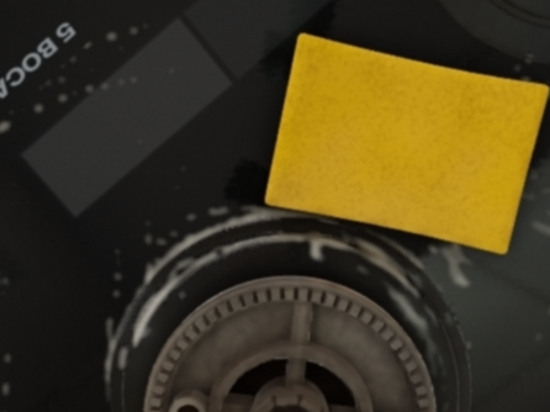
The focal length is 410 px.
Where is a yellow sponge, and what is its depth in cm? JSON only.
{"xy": [373, 106], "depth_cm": 18.8}
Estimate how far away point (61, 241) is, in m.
0.215
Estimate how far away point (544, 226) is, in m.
0.212
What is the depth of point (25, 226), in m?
0.214
